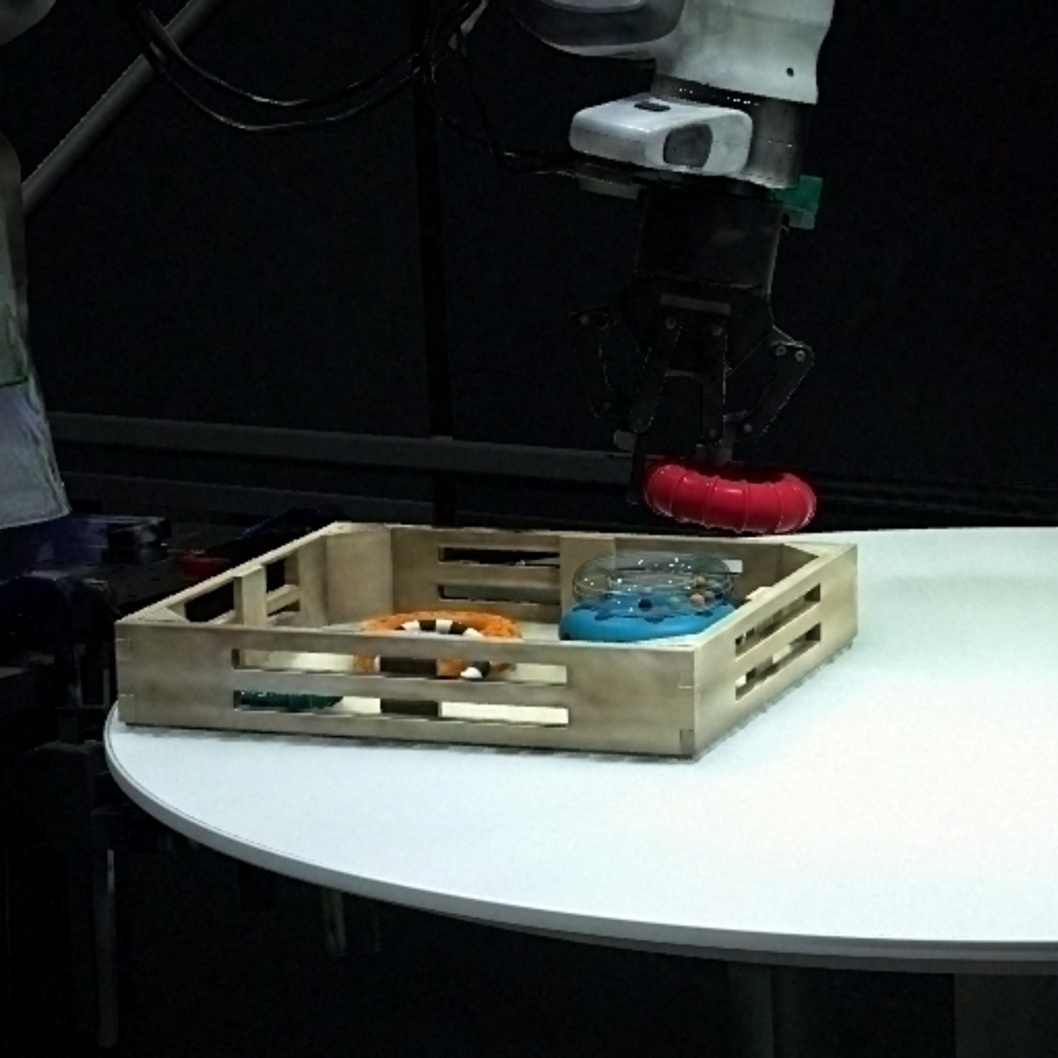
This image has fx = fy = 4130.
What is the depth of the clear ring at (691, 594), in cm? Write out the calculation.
Physical size ≈ 8.3 cm
Edges: (572, 584), (733, 584)
Size in the image = 733 - 572 = 161 px
Depth = focal length × physical size / size in the image = 4130 × 8.3 / 161 = 212.9 cm
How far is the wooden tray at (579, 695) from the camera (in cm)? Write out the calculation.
Physical size ≈ 37.1 cm
Edges: (116, 623), (834, 653)
Size in the image = √((834 - 116)² + (653 - 623)²) = 719 px
Depth = focal length × physical size / size in the image = 4130 × 37.1 / 719 = 213.1 cm
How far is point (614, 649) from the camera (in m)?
1.946
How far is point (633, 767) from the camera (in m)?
1.934
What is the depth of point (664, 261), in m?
2.221
